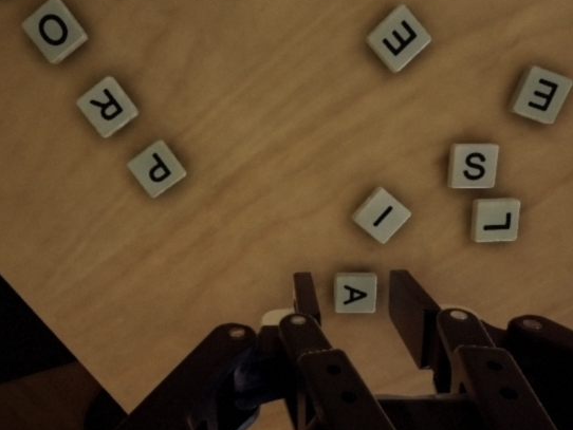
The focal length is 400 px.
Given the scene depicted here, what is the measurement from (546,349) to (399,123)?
0.10 metres

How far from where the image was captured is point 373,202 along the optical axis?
0.572 ft

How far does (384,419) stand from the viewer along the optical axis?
0.255ft

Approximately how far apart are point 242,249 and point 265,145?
0.05 metres

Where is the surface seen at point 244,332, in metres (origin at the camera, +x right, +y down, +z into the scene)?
(-0.012, 0.033, 0.115)

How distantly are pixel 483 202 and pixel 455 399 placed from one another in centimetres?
10.6

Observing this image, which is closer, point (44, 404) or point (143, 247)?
point (143, 247)

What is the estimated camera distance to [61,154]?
17.0 cm

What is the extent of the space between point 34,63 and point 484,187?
0.645 ft

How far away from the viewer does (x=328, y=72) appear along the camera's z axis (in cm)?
16.5

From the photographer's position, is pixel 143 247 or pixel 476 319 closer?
pixel 476 319

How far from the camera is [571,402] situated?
115 millimetres

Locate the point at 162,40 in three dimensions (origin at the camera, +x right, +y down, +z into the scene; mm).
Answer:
(-51, -71, 160)

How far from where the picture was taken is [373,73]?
0.542ft

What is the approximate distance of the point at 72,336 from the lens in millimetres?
192

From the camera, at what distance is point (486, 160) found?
0.561 feet

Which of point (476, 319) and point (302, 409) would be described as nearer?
point (302, 409)

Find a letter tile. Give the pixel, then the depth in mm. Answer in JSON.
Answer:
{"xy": [354, 293], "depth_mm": 185}
